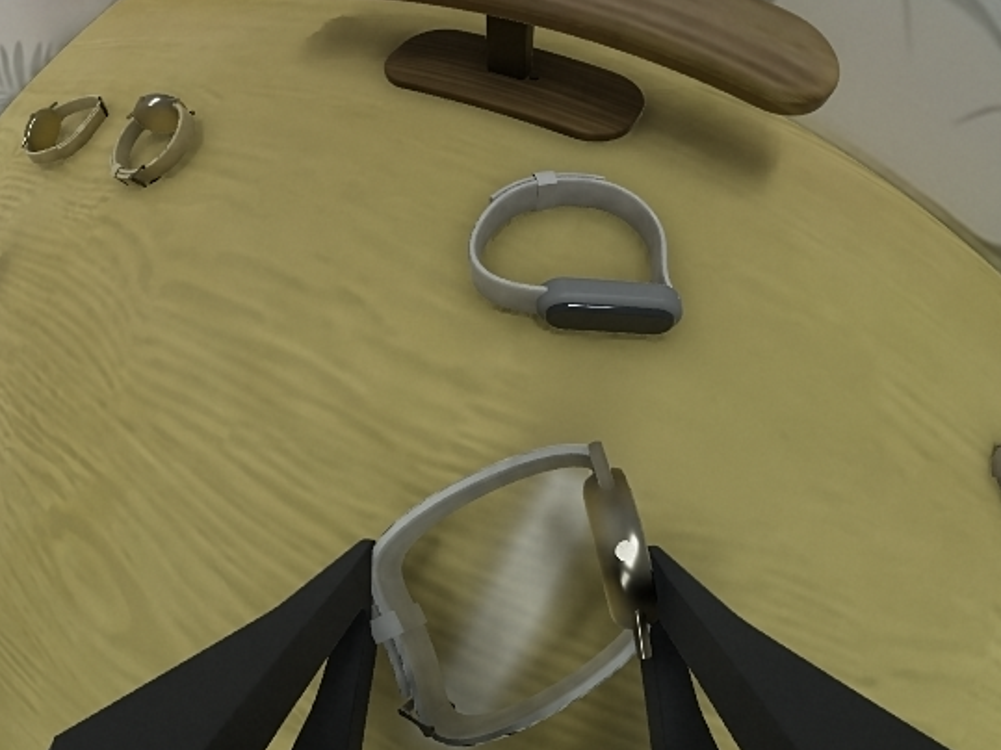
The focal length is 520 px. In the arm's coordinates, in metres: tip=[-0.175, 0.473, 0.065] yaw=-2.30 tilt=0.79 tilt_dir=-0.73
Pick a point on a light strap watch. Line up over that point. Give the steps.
Light strap watch: pixel (162, 119)
Where the gripper would land: (510, 566)
Error right in the picture: about -0.191 m
Error up in the picture: about 0.205 m
Picture right, in the arm's axes = (cos(yaw), sin(yaw)) = (cos(-2.30), sin(-2.30)) = (-0.666, -0.746)
Picture up, in the arm's axes = (-sin(yaw), cos(yaw)) = (0.746, -0.666)
Move = error right * picture right + error up * picture up = -0.191 * (-0.666, -0.746) + 0.205 * (0.746, -0.666) = (0.280, 0.006) m
New position = tip + move = (-0.175, 0.473) + (0.280, 0.006) = (0.105, 0.479) m
Length of the move = sqrt(0.280^2 + 0.006^2) = 0.280 m
Lined up before moving (within 0.02 m)? 0.280 >= 0.02, so no
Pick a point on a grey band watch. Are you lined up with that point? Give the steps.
Grey band watch: pixel (572, 309)
Where the gripper would land: (510, 566)
Error right in the picture: about 0.017 m
Error up in the picture: about 0.078 m
Picture right, in the arm's axes = (cos(yaw), sin(yaw)) = (cos(-2.30), sin(-2.30)) = (-0.666, -0.746)
Picture up, in the arm's axes = (-sin(yaw), cos(yaw)) = (0.746, -0.666)
Move = error right * picture right + error up * picture up = 0.017 * (-0.666, -0.746) + 0.078 * (0.746, -0.666) = (0.047, -0.065) m
New position = tip + move = (-0.175, 0.473) + (0.047, -0.065) = (-0.128, 0.408) m
Length of the move = sqrt(0.047^2 + (-0.065)^2) = 0.080 m
Lined up (within 0.02 m)? 0.080 >= 0.02, so no
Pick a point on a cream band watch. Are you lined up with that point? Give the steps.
Cream band watch: pixel (49, 130)
Where the gripper would land: (510, 566)
Error right in the picture: about -0.325 m
Error up in the picture: about 0.246 m
Picture right, in the arm's axes = (cos(yaw), sin(yaw)) = (cos(-2.30), sin(-2.30)) = (-0.666, -0.746)
Picture up, in the arm's axes = (-sin(yaw), cos(yaw)) = (0.746, -0.666)
Move = error right * picture right + error up * picture up = -0.325 * (-0.666, -0.746) + 0.246 * (0.746, -0.666) = (0.400, 0.079) m
New position = tip + move = (-0.175, 0.473) + (0.400, 0.079) = (0.225, 0.552) m
Length of the move = sqrt(0.400^2 + 0.079^2) = 0.408 m
Lined up (within 0.02 m)? 0.408 >= 0.02, so no
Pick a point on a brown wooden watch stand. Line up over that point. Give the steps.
Brown wooden watch stand: pixel (660, 32)
Where the gripper would land: (510, 566)
Error right in the picture: about 0.047 m
Error up in the picture: about 0.174 m
Picture right, in the arm's axes = (cos(yaw), sin(yaw)) = (cos(-2.30), sin(-2.30)) = (-0.666, -0.746)
Picture up, in the arm's axes = (-sin(yaw), cos(yaw)) = (0.746, -0.666)
Move = error right * picture right + error up * picture up = 0.047 * (-0.666, -0.746) + 0.174 * (0.746, -0.666) = (0.099, -0.151) m
New position = tip + move = (-0.175, 0.473) + (0.099, -0.151) = (-0.076, 0.322) m
Length of the move = sqrt(0.099^2 + (-0.151)^2) = 0.181 m
Lined up before moving (within 0.02 m)? 0.181 >= 0.02, so no
